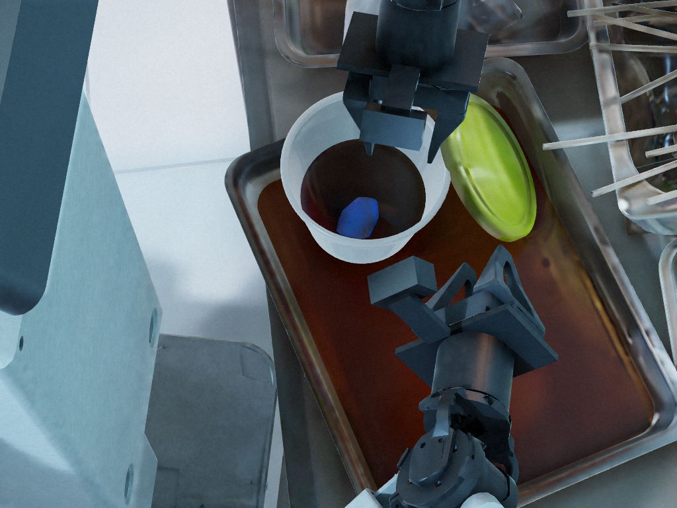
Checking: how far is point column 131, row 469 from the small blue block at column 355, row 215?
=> 0.28m
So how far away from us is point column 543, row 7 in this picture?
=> 1.40m
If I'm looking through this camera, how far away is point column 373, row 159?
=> 1.31m
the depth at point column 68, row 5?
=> 0.73m
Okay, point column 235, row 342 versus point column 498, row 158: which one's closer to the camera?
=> point column 498, row 158
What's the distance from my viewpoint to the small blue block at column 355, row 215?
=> 1.27m
